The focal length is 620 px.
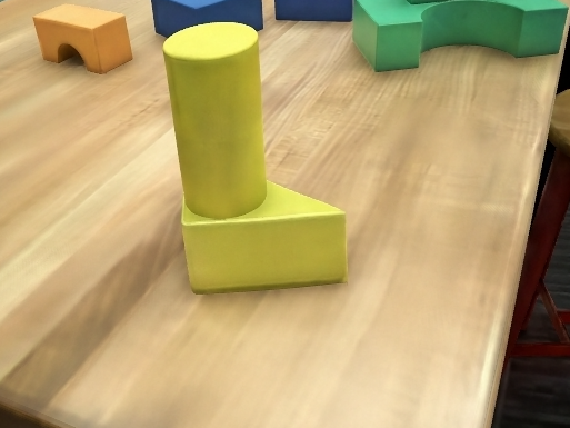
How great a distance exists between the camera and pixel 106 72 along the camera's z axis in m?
0.517

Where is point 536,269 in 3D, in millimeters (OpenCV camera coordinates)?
(457, 101, 1148)

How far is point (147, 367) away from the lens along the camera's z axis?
0.256 metres

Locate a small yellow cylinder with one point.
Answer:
(211, 180)

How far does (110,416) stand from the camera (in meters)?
0.237

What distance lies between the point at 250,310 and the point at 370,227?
8.5cm

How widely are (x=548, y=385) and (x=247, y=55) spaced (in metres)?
1.439

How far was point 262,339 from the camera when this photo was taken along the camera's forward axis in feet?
0.875

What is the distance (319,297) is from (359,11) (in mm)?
312

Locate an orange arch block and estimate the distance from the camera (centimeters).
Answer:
(83, 37), 50.1 centimeters

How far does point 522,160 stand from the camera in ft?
1.235

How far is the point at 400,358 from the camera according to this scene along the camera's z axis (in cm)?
25.6

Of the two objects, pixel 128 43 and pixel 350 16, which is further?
pixel 350 16

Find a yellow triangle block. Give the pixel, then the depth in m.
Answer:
(263, 257), 0.282 m

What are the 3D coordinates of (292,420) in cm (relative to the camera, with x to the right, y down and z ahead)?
(0.3, 7.7, 23.3)

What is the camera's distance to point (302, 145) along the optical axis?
0.403m

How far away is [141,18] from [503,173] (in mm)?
420

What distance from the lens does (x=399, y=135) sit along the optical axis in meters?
0.408

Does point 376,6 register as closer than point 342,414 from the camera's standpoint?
No

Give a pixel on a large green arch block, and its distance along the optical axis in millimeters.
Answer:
(392, 20), 476 millimeters

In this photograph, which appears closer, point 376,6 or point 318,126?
point 318,126
